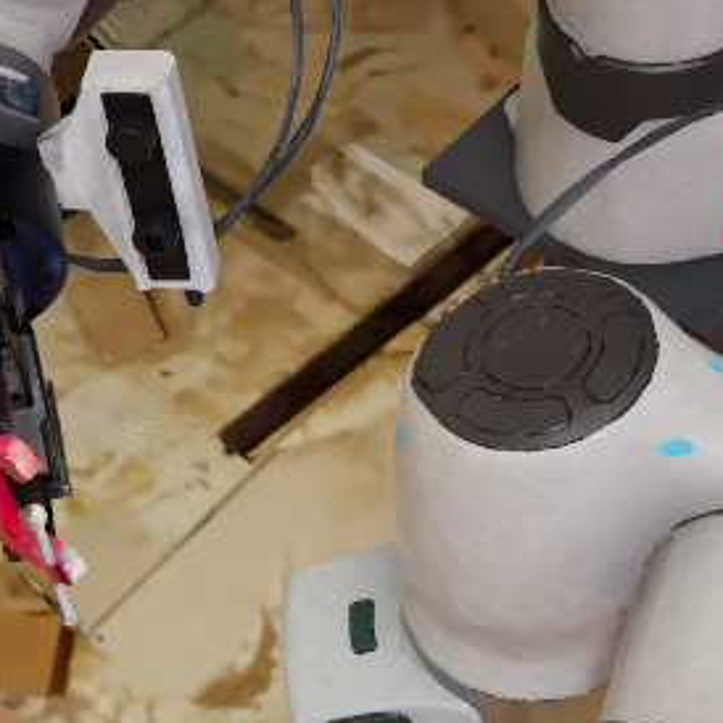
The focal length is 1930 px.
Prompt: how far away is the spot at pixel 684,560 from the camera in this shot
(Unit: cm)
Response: 55.8

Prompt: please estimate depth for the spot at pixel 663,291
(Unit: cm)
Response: 103.5

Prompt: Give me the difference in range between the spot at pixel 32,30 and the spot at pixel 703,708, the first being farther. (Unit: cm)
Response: 36.0

